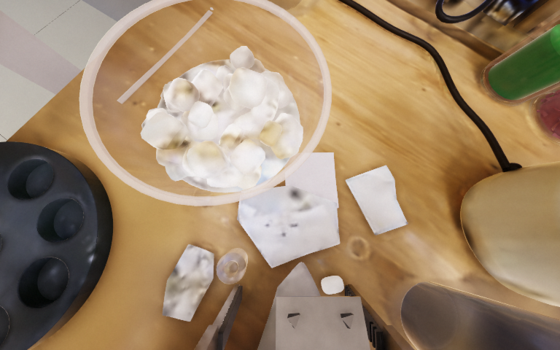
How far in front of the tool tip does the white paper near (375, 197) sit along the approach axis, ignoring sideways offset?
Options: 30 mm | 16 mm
16 mm
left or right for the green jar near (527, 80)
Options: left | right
right
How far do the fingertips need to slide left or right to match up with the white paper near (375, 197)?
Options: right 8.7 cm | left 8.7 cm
right 8.7 cm
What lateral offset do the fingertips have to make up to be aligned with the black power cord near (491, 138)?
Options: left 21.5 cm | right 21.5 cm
right 21.5 cm
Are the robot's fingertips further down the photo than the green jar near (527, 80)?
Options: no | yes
yes
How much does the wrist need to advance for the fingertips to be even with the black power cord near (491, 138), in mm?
16 mm
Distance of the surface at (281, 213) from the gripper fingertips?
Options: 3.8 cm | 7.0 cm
7.0 cm
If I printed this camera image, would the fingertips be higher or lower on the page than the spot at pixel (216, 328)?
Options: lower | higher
higher
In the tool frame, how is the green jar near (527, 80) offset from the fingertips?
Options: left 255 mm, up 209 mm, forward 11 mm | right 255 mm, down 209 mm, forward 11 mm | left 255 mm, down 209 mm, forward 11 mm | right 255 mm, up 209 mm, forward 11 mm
right 255 mm, up 209 mm, forward 11 mm
